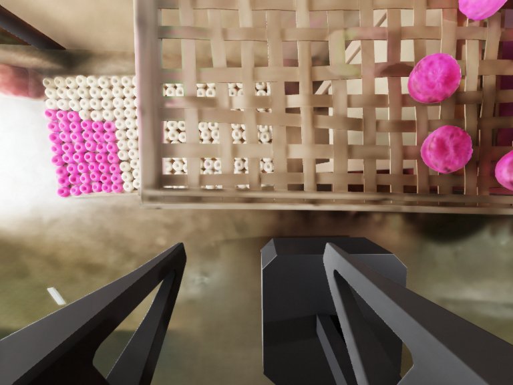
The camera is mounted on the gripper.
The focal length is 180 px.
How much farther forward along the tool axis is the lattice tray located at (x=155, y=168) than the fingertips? 15.5 centimetres
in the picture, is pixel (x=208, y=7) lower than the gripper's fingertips No
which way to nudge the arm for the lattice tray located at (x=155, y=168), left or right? Left
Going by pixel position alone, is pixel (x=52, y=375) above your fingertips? No
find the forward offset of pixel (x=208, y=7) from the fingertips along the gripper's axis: 25.1 centimetres
